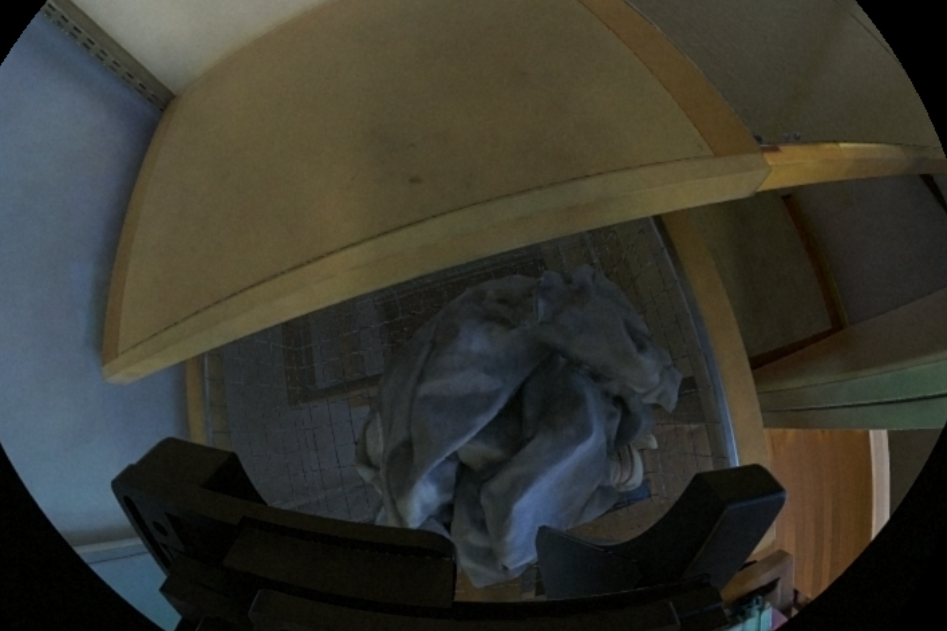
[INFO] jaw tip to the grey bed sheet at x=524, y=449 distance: 14.1 centimeters
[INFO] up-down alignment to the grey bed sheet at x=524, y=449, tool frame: Down: 4.4 centimeters
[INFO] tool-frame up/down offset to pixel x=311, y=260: Up: 10.8 centimeters
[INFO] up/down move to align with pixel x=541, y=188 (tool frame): Up: 14.8 centimeters
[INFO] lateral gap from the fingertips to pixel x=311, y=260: Left: 9.1 centimeters
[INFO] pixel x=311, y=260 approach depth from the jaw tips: 9.4 centimeters
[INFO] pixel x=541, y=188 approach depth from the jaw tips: 8.9 centimeters
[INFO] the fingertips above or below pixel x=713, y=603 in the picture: Above
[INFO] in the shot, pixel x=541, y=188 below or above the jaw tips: Above
